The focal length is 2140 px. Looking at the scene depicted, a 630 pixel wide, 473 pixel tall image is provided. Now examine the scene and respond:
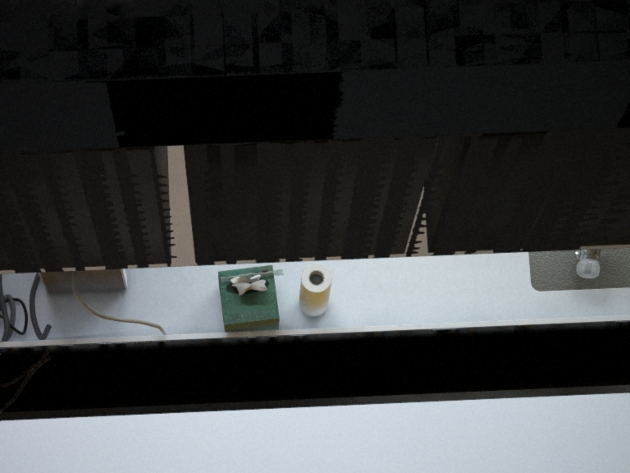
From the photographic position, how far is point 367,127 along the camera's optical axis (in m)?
3.136

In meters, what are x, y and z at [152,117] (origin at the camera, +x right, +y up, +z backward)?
(-0.241, 0.178, -3.184)

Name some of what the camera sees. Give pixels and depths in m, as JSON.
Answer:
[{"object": "white paper towel roll", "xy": [313, 273], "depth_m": 4.415}, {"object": "translucent white knob", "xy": [593, 272], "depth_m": 4.568}, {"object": "green tissue box", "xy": [245, 287], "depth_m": 4.463}]

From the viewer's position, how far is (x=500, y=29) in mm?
2906

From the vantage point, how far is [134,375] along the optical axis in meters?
4.898

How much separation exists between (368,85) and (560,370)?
2.277 m

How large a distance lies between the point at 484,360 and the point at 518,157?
1.658 m

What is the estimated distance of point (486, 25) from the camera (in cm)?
290.7

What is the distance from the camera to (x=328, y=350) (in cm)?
472.5

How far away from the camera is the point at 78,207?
11.435ft

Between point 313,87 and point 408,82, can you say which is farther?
point 313,87

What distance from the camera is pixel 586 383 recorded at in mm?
5283

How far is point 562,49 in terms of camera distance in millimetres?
2902

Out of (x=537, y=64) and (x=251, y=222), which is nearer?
(x=537, y=64)

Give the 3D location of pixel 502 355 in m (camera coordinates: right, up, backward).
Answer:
(0.427, -0.270, -4.881)

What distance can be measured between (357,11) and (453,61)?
0.147m

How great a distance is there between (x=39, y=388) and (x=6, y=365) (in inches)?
11.47

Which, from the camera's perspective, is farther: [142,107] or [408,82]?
[142,107]
